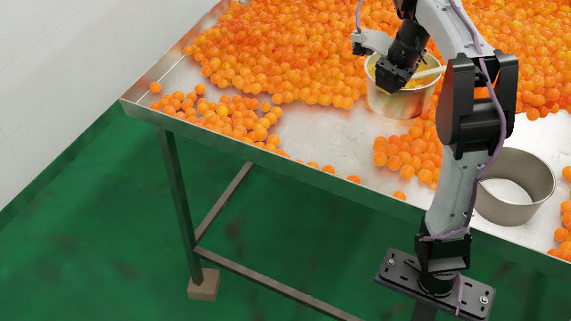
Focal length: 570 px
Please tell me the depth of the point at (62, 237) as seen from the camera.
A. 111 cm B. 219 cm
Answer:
B.
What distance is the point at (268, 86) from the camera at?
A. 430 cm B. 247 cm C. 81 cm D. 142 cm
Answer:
D.
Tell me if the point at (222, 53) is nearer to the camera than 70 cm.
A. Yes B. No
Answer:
B.
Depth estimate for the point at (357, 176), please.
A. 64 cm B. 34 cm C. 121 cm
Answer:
C.
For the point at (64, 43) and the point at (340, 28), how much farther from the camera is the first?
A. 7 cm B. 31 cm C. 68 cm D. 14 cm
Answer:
C.
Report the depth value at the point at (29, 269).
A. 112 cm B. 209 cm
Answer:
B.
